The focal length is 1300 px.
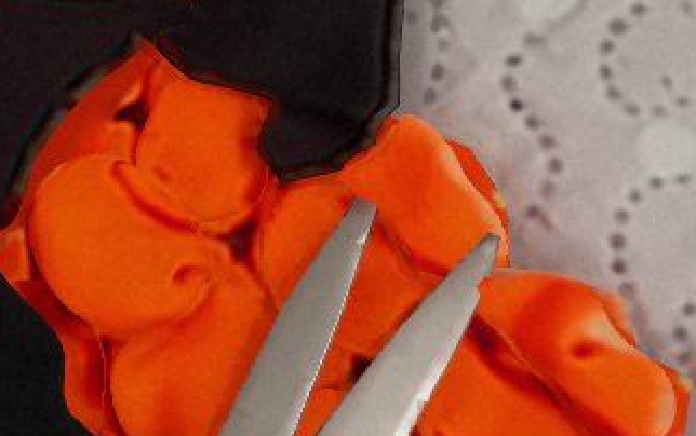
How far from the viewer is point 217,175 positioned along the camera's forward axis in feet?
0.666

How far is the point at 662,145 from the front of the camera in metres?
0.206

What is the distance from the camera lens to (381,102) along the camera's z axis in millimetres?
201

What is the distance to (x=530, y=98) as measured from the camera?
20.7 cm

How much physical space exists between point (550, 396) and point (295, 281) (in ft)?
0.136

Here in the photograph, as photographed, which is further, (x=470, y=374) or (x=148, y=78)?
(x=148, y=78)

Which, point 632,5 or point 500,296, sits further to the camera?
point 632,5

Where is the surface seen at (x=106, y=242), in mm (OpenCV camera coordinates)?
(-37, 4, 199)

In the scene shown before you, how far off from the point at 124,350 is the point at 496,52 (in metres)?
0.075

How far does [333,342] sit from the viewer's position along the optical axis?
0.637 ft

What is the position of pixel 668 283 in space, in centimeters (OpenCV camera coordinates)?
(4.9, 1.0, 20.1)

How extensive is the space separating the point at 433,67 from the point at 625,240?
0.041 meters

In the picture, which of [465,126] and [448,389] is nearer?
[448,389]

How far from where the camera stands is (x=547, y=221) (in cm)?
20.3

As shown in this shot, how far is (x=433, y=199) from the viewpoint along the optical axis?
188 mm

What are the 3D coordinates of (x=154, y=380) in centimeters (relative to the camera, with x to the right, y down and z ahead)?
(-2.8, 2.4, 19.0)

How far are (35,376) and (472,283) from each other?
0.216 ft

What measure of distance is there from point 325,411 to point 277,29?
0.209 feet

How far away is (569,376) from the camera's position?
18.2 centimetres

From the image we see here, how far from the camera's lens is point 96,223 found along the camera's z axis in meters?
0.200
